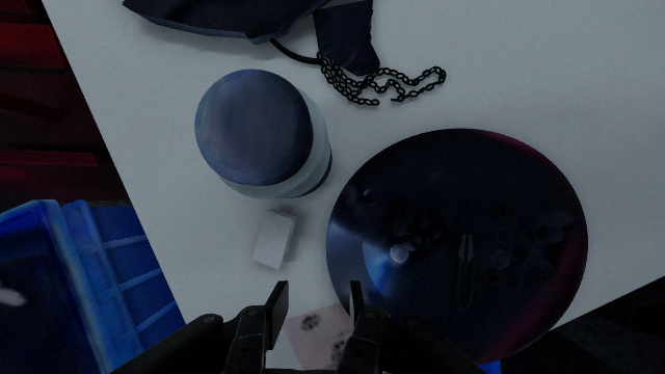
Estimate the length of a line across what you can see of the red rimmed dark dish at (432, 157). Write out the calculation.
Physical size ~ 25.2 cm
Opposite edges: (340, 191), (579, 284)
Size in pixels = sqrt((579 - 340)**2 + (284 - 191)**2) = 256 px
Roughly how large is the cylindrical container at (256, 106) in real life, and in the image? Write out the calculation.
Physical size ~ 6.4 cm
Opposite edges: (194, 127), (312, 127)
Size in pixels = 312 - 194 = 118 px
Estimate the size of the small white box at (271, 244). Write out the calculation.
Physical size ~ 5.5 cm
Opposite edges: (266, 265), (281, 212)
Size in pixels = sqrt((281 - 266)**2 + (265 - 212)**2) = 55 px
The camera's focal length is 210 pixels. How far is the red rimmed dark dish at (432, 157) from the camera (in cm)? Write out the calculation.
Depth = focal length * physical size / size in pixels = 210 * 25.2 / 256 = 20.7 cm
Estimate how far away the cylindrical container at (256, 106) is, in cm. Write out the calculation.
Depth = focal length * physical size / size in pixels = 210 * 6.4 / 118 = 11.4 cm
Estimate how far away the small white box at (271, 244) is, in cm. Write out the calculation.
Depth = focal length * physical size / size in pixels = 210 * 5.5 / 55 = 21.0 cm
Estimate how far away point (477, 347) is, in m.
0.217
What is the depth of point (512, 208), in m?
0.225
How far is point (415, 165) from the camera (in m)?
0.227
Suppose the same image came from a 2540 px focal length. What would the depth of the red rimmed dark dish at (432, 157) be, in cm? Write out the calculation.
Depth = focal length * physical size / size in pixels = 2540 * 25.2 / 256 = 250.0 cm
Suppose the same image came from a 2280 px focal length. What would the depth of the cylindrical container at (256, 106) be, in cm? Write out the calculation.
Depth = focal length * physical size / size in pixels = 2280 * 6.4 / 118 = 123.7 cm
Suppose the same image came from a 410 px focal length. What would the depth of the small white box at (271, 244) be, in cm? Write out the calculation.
Depth = focal length * physical size / size in pixels = 410 * 5.5 / 55 = 41.0 cm
